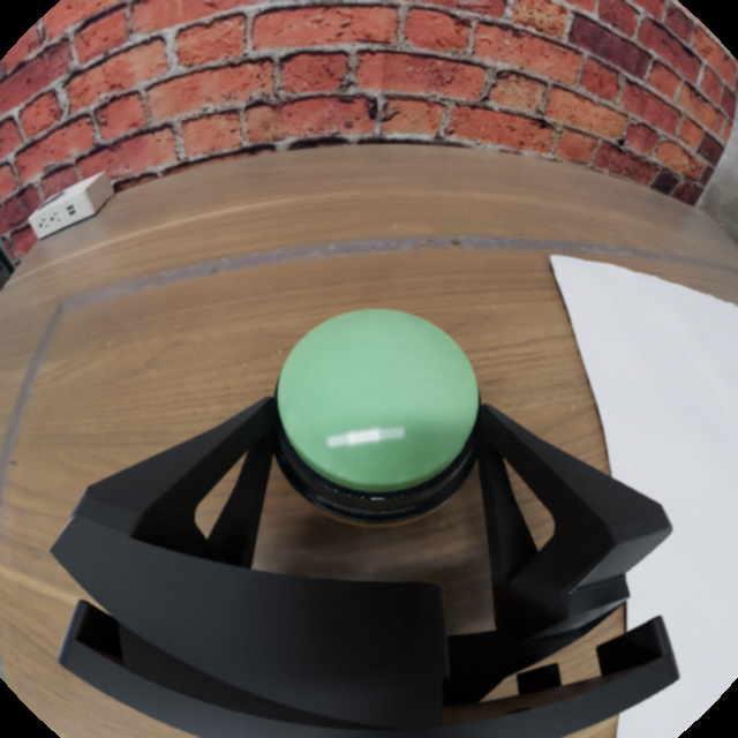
Can you see whether the white box located at (93, 190) or the green button located at (370, 431) is farther from the camera? white box
Is point (482, 412) more remote from the camera than point (137, 145)? Reply YES or NO. NO
depth from camera for point (226, 256)
In mm, please. 247
Say the depth of point (586, 645). In mm, please. 98
How far away from the viewer does point (487, 588) sit (mm)? 122
Tell me whether point (20, 406) is closer to the camera than point (337, 623). Reply YES or NO. NO
